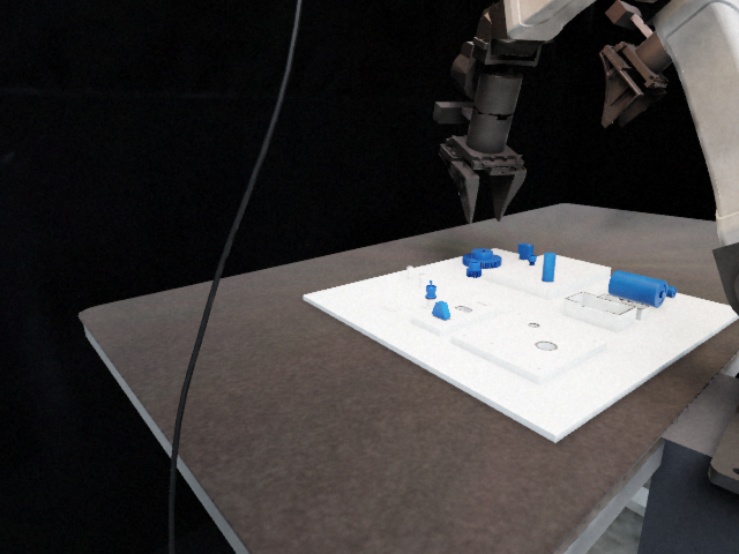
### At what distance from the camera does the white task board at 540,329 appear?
The depth of the white task board at 540,329 is 19.4 in.

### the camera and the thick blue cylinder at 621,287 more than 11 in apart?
Yep.

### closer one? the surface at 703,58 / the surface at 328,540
In the depth comparison of the surface at 703,58 and the surface at 328,540, the closer one is the surface at 328,540.

